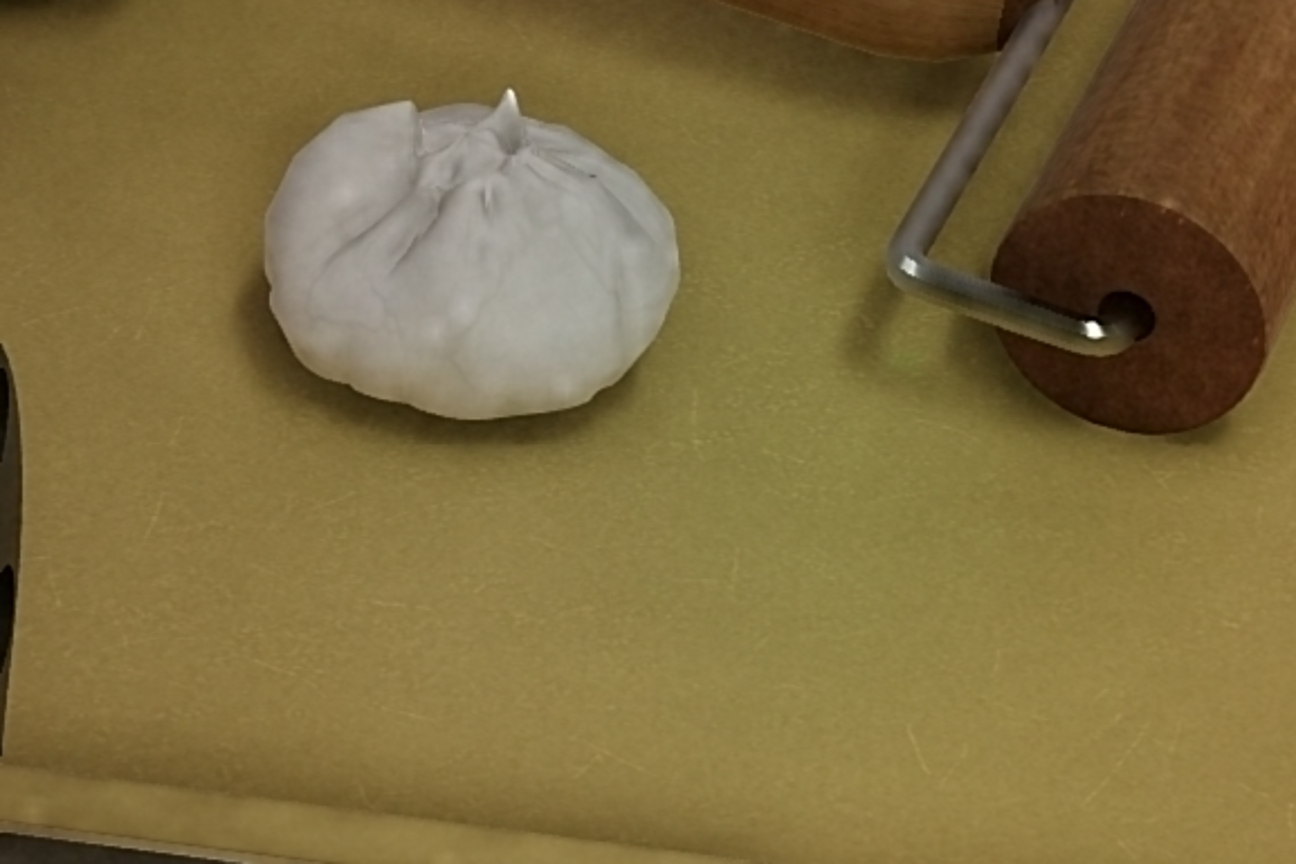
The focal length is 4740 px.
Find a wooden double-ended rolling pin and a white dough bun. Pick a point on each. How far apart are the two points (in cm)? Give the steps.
Wooden double-ended rolling pin: pixel (1162, 290), depth ≈ 48.2 cm
White dough bun: pixel (468, 295), depth ≈ 47.1 cm
Difference across the image ≈ 7.0 cm
Depth difference = 48.2 − 47.1 = 1.1 cm
Distance = √(difference across the image² + depth difference²) = √(7.0² + 1.1²) = 7.1 cm
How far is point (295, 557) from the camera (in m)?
0.468
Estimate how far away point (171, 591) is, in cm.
46.3
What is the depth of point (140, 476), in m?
0.477
